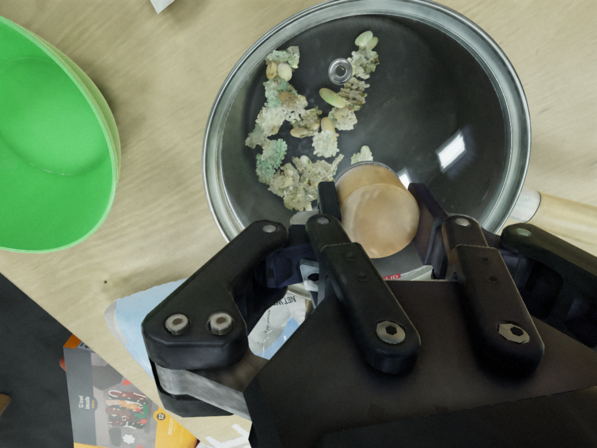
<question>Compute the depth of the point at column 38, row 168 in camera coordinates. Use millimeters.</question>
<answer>around 293 mm</answer>
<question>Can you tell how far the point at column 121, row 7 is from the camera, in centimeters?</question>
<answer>around 23.9 cm</answer>
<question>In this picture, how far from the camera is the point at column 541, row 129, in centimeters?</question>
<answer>around 26.8 cm</answer>
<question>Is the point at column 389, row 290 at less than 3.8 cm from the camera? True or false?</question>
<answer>false</answer>
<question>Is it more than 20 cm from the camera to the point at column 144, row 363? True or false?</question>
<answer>true</answer>
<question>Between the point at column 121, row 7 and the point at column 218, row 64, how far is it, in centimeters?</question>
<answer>around 7.0 cm</answer>
